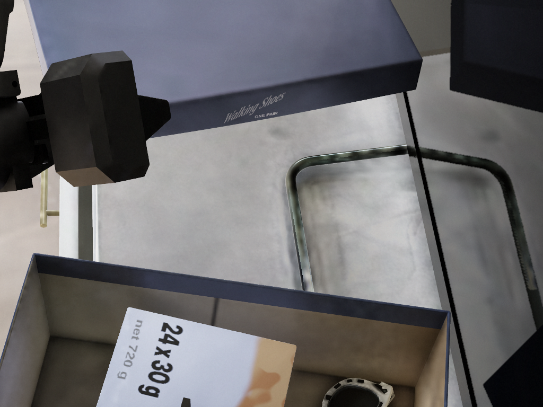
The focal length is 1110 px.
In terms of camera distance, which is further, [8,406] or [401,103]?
[401,103]

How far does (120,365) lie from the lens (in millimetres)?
699

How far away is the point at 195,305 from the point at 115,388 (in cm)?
9.2

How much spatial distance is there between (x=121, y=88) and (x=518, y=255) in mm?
305

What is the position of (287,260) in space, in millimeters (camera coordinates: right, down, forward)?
(12, 45, 886)

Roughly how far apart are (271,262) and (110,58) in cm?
38.4

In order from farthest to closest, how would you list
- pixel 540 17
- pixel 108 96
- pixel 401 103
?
1. pixel 401 103
2. pixel 540 17
3. pixel 108 96

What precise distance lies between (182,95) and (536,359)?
303 millimetres

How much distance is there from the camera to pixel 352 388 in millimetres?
797

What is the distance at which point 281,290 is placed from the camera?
2.373 ft

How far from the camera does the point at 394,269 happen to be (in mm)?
896

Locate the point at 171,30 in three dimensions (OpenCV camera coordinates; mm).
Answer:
(-74, -128, 820)

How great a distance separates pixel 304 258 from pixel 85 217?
0.631m

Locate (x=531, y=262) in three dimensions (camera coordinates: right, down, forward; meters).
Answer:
(0.161, 0.037, 0.690)

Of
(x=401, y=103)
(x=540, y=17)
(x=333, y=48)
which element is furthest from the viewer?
(x=401, y=103)

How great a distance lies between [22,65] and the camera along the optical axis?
68.67 inches

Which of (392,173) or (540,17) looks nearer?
(540,17)

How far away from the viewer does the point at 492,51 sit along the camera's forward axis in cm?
75.1

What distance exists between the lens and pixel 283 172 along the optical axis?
935mm

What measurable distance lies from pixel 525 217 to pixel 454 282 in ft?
0.433

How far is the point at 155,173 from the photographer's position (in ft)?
3.004

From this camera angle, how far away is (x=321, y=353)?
79.1cm

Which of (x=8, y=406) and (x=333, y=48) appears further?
(x=333, y=48)
